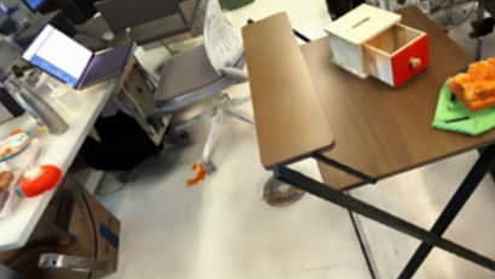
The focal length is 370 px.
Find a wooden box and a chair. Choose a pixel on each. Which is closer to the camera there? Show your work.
Wooden box: at (353, 50), depth ≈ 96.9 cm
Chair: at (193, 67), depth ≈ 184.4 cm
Comparison: 96.9 < 184.4
Closer to the camera: wooden box
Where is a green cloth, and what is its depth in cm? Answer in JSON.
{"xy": [451, 115], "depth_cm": 81.7}
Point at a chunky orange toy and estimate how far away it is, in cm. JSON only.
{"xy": [471, 91], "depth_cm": 76.6}
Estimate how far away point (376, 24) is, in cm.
95.6
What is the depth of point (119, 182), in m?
2.15
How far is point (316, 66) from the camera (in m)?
1.11
